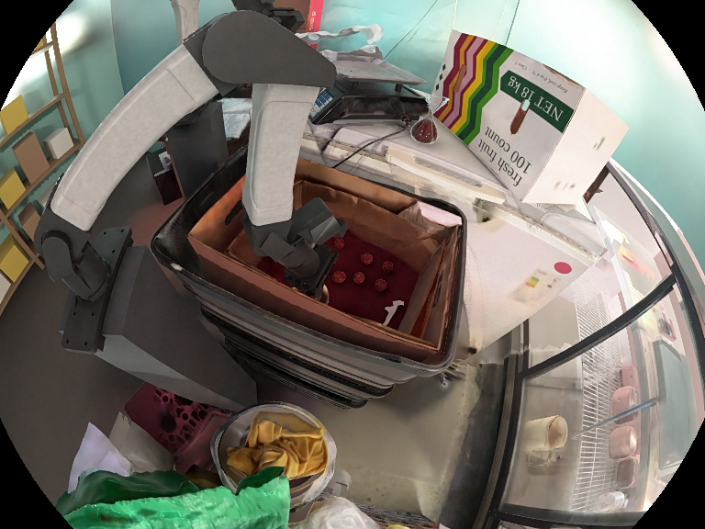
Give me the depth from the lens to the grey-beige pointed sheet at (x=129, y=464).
It's about 333 mm away.
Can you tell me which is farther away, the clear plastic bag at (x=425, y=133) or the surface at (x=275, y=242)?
Looks like the clear plastic bag at (x=425, y=133).
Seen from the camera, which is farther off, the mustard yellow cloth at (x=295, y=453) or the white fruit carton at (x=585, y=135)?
The farther one is the mustard yellow cloth.
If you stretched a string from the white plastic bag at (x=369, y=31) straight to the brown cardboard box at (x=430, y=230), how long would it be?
Just about 656 mm.
